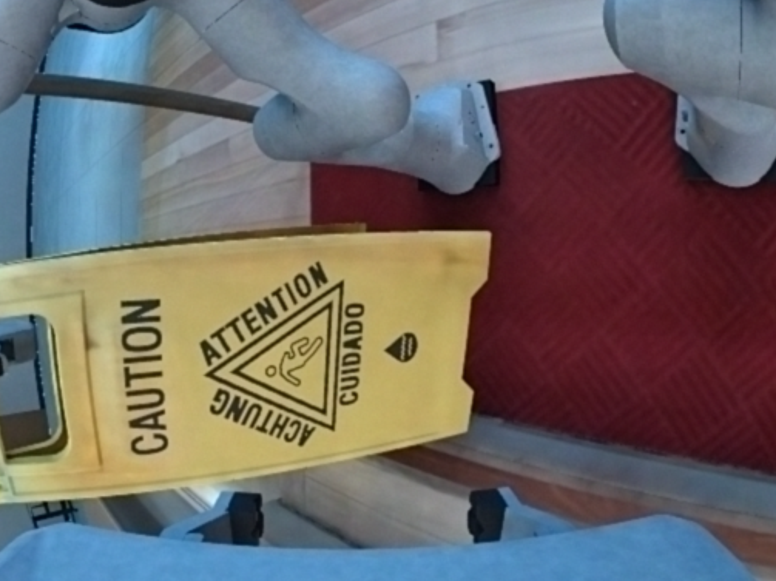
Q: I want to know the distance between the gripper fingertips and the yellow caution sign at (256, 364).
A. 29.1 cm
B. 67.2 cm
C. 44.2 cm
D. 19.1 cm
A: A
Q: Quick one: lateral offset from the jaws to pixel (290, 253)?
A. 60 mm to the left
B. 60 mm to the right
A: A
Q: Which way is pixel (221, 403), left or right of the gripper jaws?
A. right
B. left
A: B
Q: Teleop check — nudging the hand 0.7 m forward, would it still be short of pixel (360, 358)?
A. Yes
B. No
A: B
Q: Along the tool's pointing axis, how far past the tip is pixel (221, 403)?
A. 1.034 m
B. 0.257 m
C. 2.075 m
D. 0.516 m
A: B
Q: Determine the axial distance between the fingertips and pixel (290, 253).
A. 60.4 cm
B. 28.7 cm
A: B
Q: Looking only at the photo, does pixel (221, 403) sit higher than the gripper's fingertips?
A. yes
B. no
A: A
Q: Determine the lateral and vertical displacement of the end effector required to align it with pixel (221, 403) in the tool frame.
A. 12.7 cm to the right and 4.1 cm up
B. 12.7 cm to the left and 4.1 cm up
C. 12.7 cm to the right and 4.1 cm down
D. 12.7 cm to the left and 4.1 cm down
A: D
